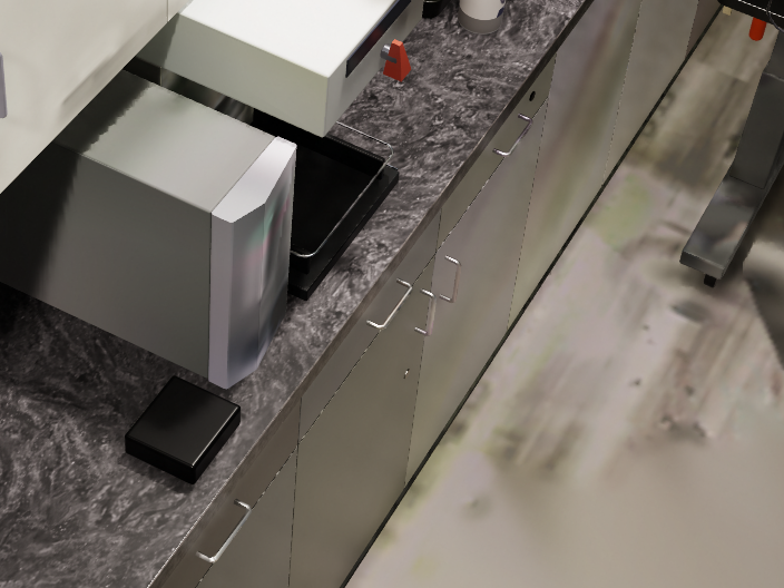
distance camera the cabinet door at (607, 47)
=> 3.72 metres
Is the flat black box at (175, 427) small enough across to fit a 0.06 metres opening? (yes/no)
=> no
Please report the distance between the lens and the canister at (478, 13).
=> 3.23 metres
